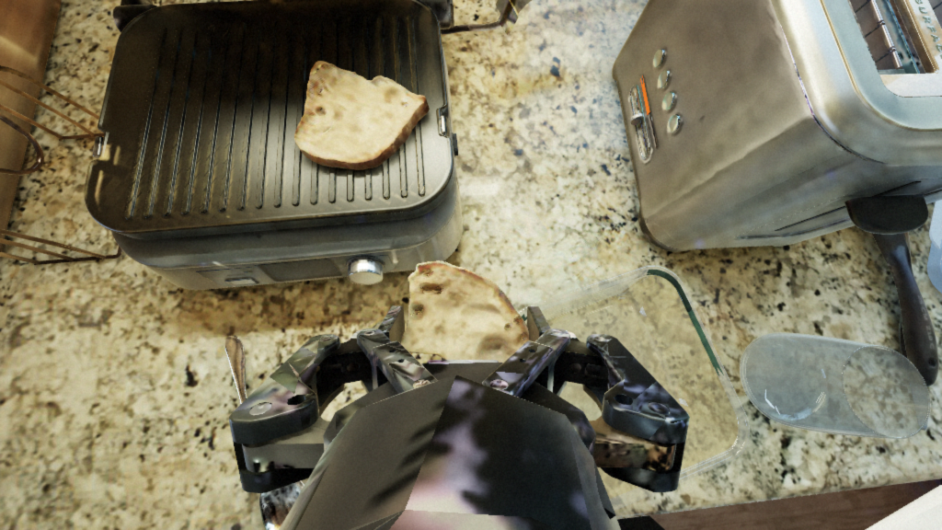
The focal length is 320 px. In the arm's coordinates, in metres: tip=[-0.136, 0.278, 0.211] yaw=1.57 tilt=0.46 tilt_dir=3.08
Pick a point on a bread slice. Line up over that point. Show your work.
Bread slice: pixel (341, 101)
Going straight down, the gripper lands at: (463, 323)
Gap right in the picture ≈ -0.101 m
Gap up in the picture ≈ 0.174 m
Picture right, in the arm's axes = (cos(yaw), sin(yaw)) = (cos(1.57), sin(1.57)) = (0.001, 1.000)
Picture up, in the arm's axes = (-sin(yaw), cos(yaw)) = (-1.000, 0.001)
Move = gap right × picture right + gap up × picture up = -0.101 × (0.001, 1.000) + 0.174 × (-1.000, 0.001) = (-0.174, -0.101) m
New position = tip + move = (-0.136, 0.278) + (-0.174, -0.101) = (-0.310, 0.177) m
Length of the move = √((-0.174)² + (-0.101)²) = 0.201 m
Lined up before the move (within 0.02 m)? 0.201 ≥ 0.02, so no
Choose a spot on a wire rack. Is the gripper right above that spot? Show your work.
Wire rack: pixel (2, 231)
Going straight down, the gripper lands at: (463, 323)
Gap right in the picture ≈ -0.373 m
Gap up in the picture ≈ 0.071 m
Picture right, in the arm's axes = (cos(yaw), sin(yaw)) = (cos(1.57), sin(1.57)) = (0.001, 1.000)
Picture up, in the arm's axes = (-sin(yaw), cos(yaw)) = (-1.000, 0.001)
Move = gap right × picture right + gap up × picture up = -0.373 × (0.001, 1.000) + 0.071 × (-1.000, 0.001) = (-0.071, -0.373) m
New position = tip + move = (-0.136, 0.278) + (-0.071, -0.373) = (-0.207, -0.095) m
Length of the move = √((-0.071)² + (-0.373)²) = 0.380 m
Lined up (within 0.02 m)? 0.380 ≥ 0.02, so no
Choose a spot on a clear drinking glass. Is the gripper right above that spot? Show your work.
Clear drinking glass: pixel (856, 393)
Going straight down, the gripper lands at: (463, 323)
Gap right in the picture ≈ 0.350 m
Gap up in the picture ≈ -0.063 m
Picture right, in the arm's axes = (cos(yaw), sin(yaw)) = (cos(1.57), sin(1.57)) = (0.001, 1.000)
Picture up, in the arm's axes = (-sin(yaw), cos(yaw)) = (-1.000, 0.001)
Move = gap right × picture right + gap up × picture up = 0.350 × (0.001, 1.000) + (-0.063) × (-1.000, 0.001) = (0.063, 0.350) m
New position = tip + move = (-0.136, 0.278) + (0.063, 0.350) = (-0.073, 0.628) m
Length of the move = √(0.063² + 0.350²) = 0.356 m
Lined up (within 0.02 m)? 0.356 ≥ 0.02, so no
